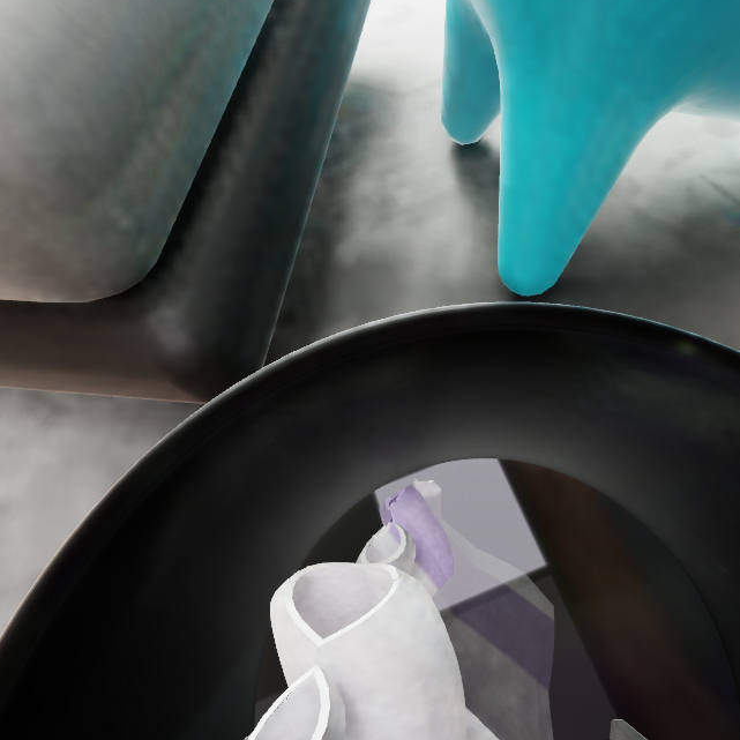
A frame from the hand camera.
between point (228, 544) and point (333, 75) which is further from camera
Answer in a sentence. Point (333, 75), it's more distant.
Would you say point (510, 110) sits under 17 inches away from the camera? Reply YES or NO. YES.
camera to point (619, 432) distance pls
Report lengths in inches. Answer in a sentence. The camera is 4.4 inches from point (619, 432).
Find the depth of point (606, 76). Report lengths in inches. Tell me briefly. About 6.6 inches from the camera.
